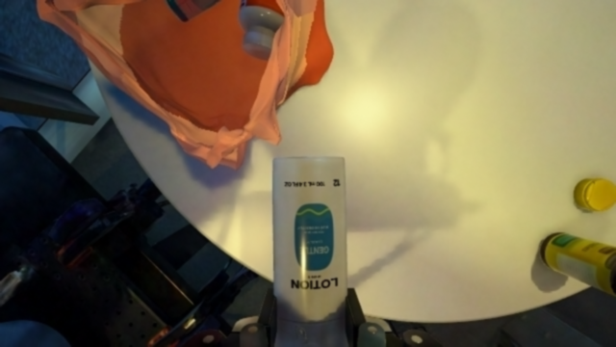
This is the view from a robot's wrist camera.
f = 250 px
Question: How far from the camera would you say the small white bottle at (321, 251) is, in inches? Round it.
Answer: 6 inches

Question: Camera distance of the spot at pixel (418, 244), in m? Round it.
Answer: 0.32 meters

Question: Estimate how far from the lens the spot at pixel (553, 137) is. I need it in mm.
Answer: 316 millimeters

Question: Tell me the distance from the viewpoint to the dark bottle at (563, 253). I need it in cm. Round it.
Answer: 29 centimeters

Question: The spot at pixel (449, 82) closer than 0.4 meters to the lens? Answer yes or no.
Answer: yes

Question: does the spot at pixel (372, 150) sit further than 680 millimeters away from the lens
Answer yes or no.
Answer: no

